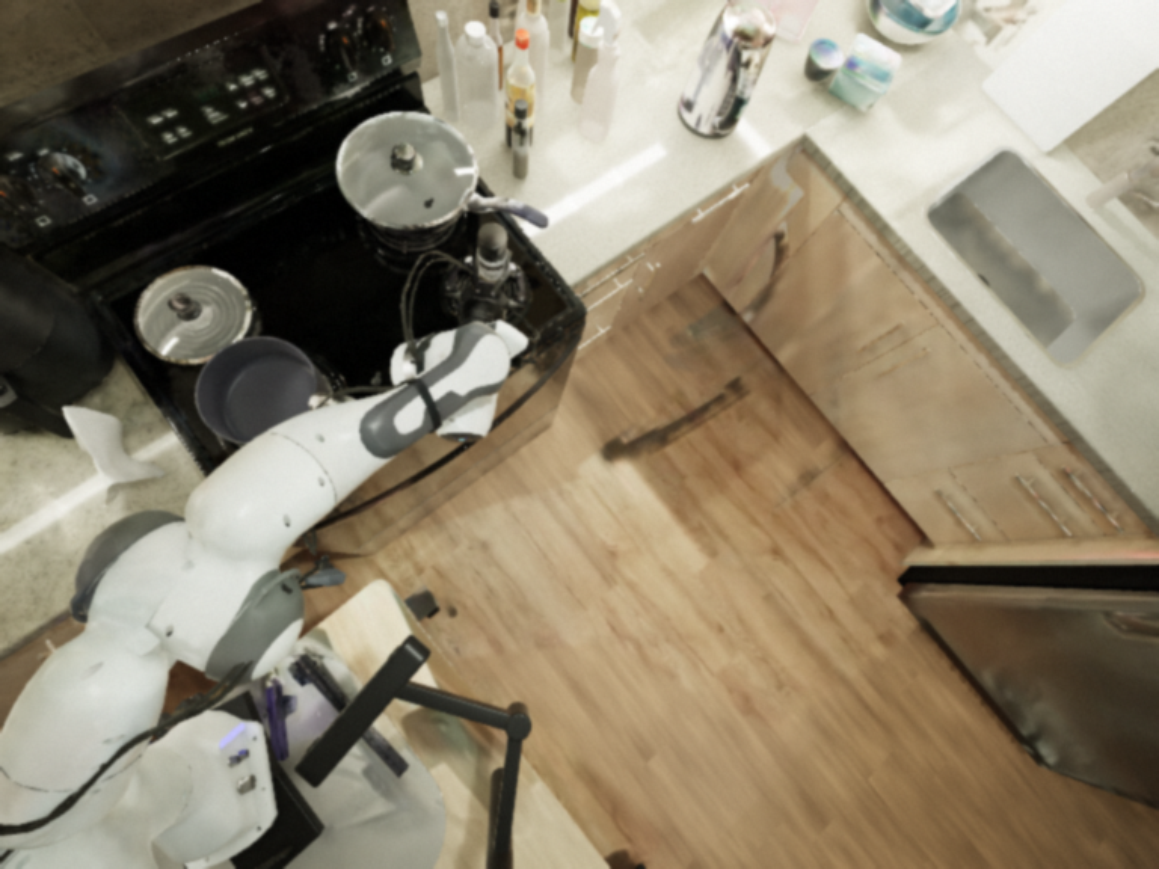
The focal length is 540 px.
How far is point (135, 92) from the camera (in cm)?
80.7
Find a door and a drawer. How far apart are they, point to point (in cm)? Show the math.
Door: at (842, 314), depth ~ 167.5 cm
Drawer: at (1023, 492), depth ~ 153.4 cm
Gap in the image plane ~ 69.2 cm
Depth gap = 167.5 - 153.4 = 14.1 cm
Straight-line distance = sqrt(gap in the image plane**2 + depth gap**2) = sqrt(69.2**2 + 14.1**2) = 70.6 cm
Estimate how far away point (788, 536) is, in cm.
203.0
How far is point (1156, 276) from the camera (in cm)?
142.6
